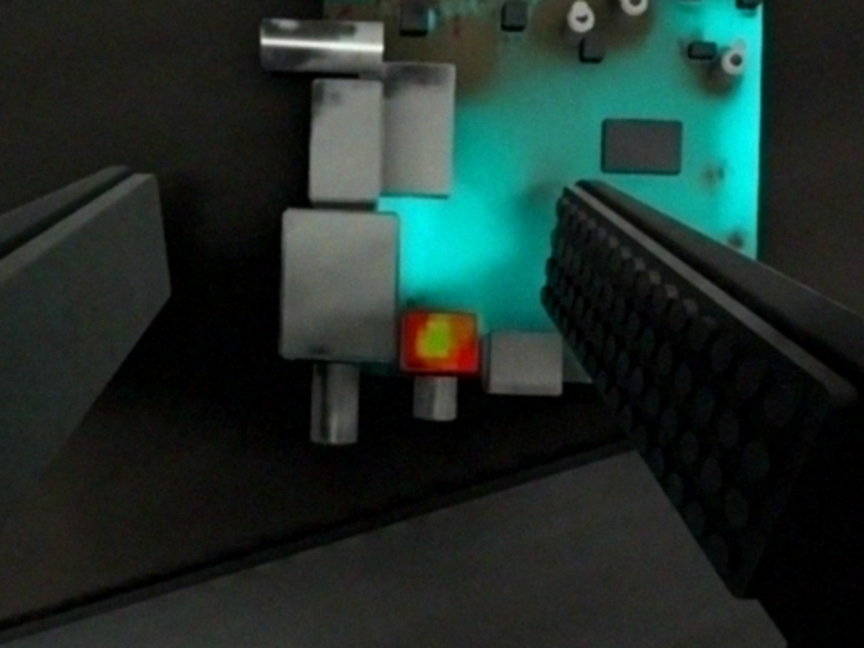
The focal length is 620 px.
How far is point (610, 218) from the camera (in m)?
0.08
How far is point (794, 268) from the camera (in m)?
0.13
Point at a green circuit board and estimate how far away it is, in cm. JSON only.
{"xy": [469, 12], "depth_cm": 12.5}
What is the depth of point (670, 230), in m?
0.07
